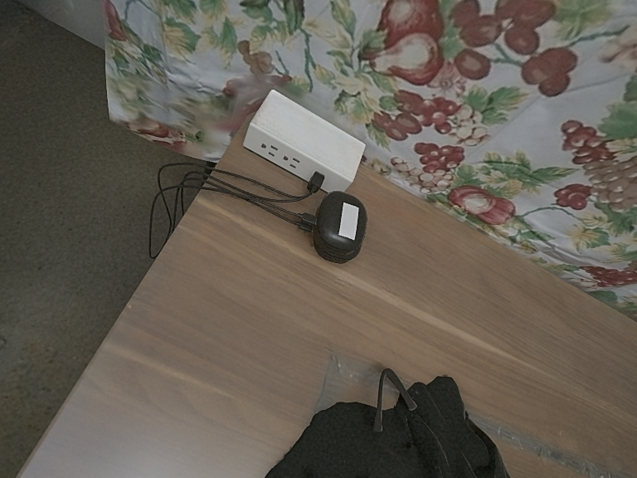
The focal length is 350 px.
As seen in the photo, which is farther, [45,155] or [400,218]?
[45,155]

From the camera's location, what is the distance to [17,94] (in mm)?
1216

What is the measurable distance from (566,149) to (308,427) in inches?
16.11

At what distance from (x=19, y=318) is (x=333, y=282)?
3.434 feet

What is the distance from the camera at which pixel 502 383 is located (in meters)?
0.464

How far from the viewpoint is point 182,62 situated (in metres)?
0.430

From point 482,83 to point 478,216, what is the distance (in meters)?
0.229

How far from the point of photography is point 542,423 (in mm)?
465

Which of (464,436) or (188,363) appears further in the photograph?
(464,436)

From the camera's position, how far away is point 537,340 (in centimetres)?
51.6

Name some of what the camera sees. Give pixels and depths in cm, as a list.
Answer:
- white power strip box (273,137): 41.3 cm
- black adapter (341,208): 39.8 cm

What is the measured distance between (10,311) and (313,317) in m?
1.053

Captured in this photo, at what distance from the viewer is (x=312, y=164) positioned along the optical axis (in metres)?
0.429

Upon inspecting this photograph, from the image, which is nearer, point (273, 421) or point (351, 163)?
point (273, 421)

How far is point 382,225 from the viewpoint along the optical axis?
48.6 cm

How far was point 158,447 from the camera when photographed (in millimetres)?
303

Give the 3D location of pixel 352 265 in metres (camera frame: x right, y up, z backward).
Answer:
(0.042, -0.034, -0.443)

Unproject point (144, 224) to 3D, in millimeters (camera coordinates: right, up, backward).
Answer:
(-599, 50, -1219)
